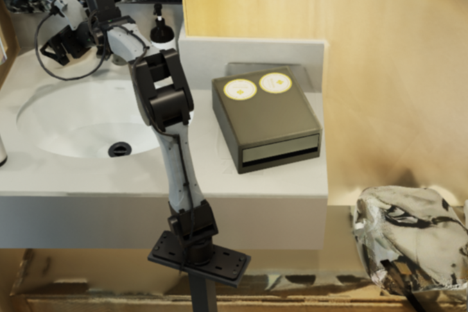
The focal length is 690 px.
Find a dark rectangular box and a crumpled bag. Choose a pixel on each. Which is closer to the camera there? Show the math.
Dark rectangular box: at (265, 117), depth: about 158.4 cm
Crumpled bag: at (409, 261), depth: about 185.9 cm
Comparison: 158.4 < 185.9
Answer: dark rectangular box
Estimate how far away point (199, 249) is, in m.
1.432
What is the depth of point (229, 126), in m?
1.560
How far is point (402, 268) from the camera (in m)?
1.854
